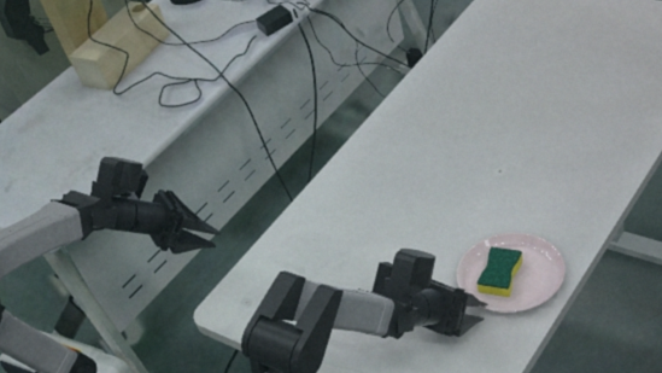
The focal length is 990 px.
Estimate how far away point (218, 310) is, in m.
1.82
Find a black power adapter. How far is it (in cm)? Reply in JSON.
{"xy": [265, 23], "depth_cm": 241.9}
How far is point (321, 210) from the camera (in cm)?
196.2
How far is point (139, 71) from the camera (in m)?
2.44
